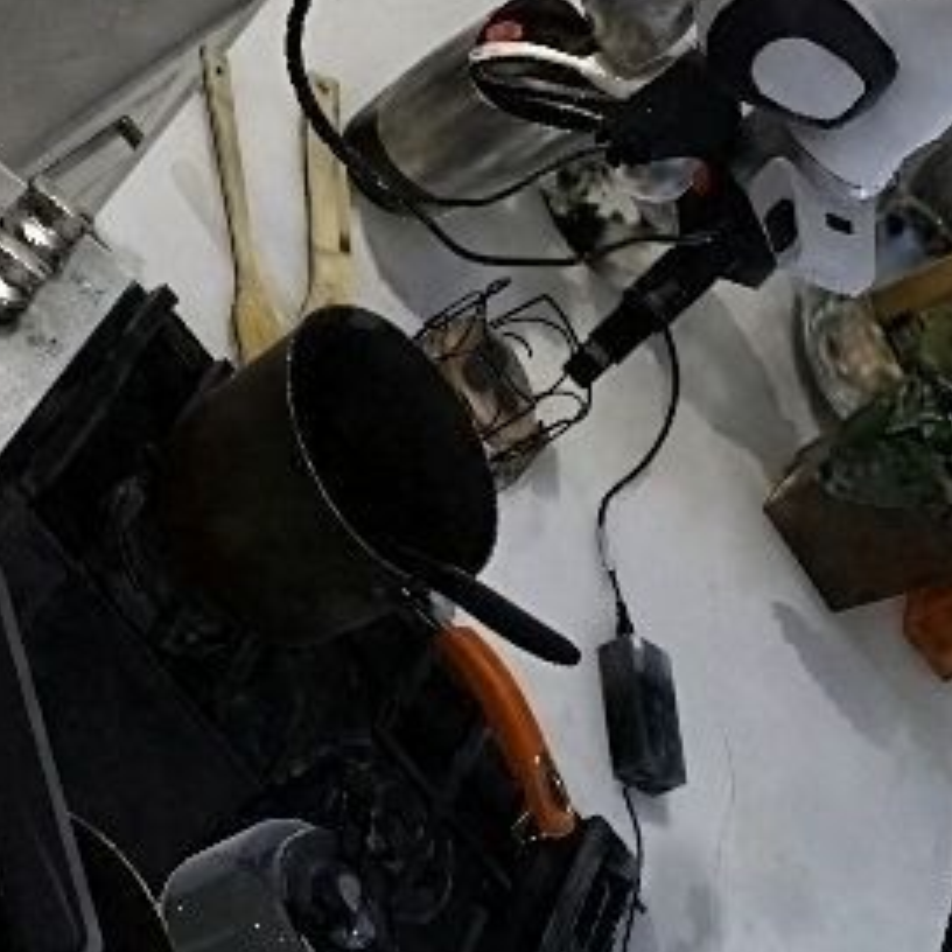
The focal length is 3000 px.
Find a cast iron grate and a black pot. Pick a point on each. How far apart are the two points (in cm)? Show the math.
Cast iron grate: pixel (446, 796), depth ≈ 195.4 cm
Black pot: pixel (358, 463), depth ≈ 193.7 cm
Gap across the image ≈ 22.3 cm
Depth gap = 195.4 - 193.7 = 1.7 cm
Straight-line distance = √(gap across the image² + depth gap²) = √(22.3² + 1.7²) = 22.4 cm
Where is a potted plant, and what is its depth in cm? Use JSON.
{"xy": [908, 530], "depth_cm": 243.1}
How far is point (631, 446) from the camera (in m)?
2.374
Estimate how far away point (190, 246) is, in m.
2.036
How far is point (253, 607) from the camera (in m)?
1.824
